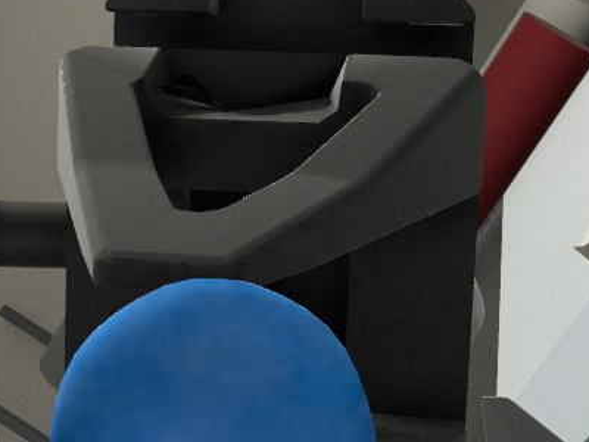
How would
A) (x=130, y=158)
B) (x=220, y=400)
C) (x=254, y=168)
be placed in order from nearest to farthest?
(x=220, y=400)
(x=130, y=158)
(x=254, y=168)

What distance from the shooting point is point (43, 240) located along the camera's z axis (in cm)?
22.5

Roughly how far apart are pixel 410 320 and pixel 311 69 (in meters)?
0.04

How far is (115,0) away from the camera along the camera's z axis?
0.20 meters

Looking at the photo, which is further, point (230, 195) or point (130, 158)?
point (230, 195)

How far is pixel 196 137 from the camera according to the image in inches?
6.60

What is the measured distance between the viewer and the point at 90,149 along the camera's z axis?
144mm

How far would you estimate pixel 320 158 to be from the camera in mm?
142

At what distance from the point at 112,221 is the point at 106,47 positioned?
0.212ft

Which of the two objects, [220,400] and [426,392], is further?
[426,392]

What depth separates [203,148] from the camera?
16.8 cm

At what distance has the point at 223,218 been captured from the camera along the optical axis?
12.1 cm

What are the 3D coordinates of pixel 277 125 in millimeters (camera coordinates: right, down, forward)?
(-3, -14, 166)

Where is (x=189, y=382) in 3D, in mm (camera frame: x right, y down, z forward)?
(-10, 16, 108)

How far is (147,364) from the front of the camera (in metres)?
0.11

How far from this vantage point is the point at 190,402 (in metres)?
0.11

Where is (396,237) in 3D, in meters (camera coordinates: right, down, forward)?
(0.016, 0.003, 0.181)

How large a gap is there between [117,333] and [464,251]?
3.34 inches

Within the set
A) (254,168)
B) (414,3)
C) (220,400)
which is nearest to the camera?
(220,400)

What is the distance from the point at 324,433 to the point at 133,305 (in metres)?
0.02

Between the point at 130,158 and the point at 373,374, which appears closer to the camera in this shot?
the point at 130,158

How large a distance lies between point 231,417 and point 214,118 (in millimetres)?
68

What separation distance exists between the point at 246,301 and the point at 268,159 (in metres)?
0.06
